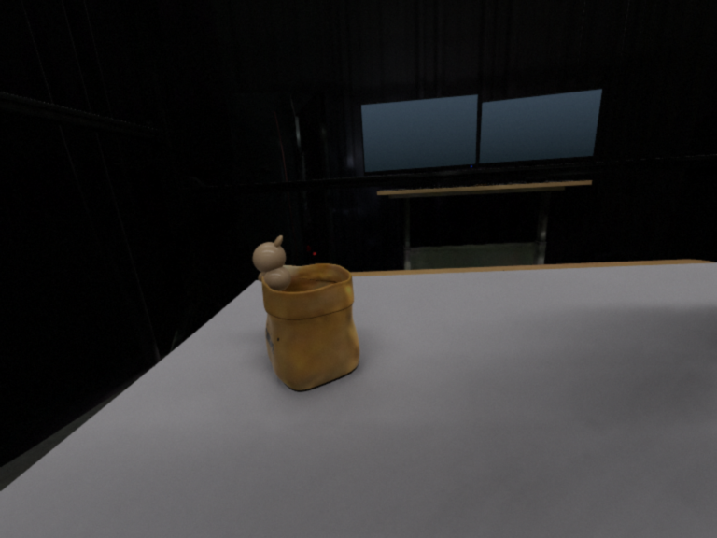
the yellow holder at (315, 358) / the surface at (180, 159) distance (mm): 1290
lens-to-yellow holder at (315, 358) distance (mm): 213
viewer distance to the surface at (130, 73) (mm): 1272
the surface at (488, 525) ↔ the surface at (77, 182) distance (mm): 1394
the surface at (488, 525) depth (from camera) (mm): 128
est. distance the surface at (130, 73) to the surface at (416, 369) (mm): 1700
the surface at (371, 509) or the surface at (180, 159) farther away: surface at (180, 159)
